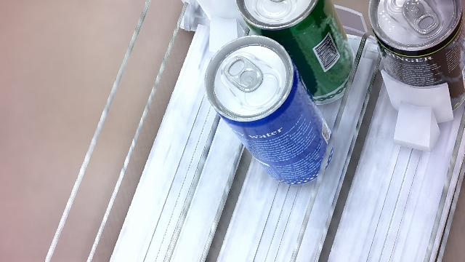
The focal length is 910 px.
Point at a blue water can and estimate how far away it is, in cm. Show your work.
Pixel: (285, 125)
Edge pixels: (235, 134), (306, 87)
Apparent size = sqrt((306 - 235)^2 + (134 - 87)^2) = 85 px
Actual size ≈ 5.0 cm
Distance = focal length * actual size / apparent size = 910 * 5.0 / 85 = 53.5 cm
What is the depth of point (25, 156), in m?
0.701
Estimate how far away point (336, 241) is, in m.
0.600
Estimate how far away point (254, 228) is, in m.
0.620
